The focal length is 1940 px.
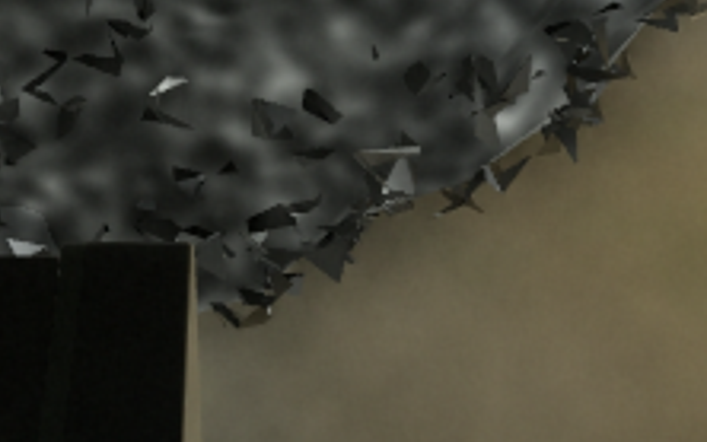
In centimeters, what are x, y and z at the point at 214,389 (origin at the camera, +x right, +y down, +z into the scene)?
(-1.4, 1.8, 20.2)

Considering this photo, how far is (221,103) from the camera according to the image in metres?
0.172

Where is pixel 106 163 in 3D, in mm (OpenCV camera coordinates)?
(-23, -5, 177)

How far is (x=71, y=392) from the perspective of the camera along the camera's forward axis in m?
0.088

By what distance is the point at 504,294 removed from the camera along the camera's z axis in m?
0.193

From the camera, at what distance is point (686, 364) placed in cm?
19.5

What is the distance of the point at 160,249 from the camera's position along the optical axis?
96 mm

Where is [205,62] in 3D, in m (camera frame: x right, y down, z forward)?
(-0.013, -0.014, 0.170)

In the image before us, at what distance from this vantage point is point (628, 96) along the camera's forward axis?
0.600ft

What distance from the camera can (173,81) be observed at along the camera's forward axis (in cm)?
17.1

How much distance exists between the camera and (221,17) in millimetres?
164

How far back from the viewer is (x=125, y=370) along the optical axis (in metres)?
0.089
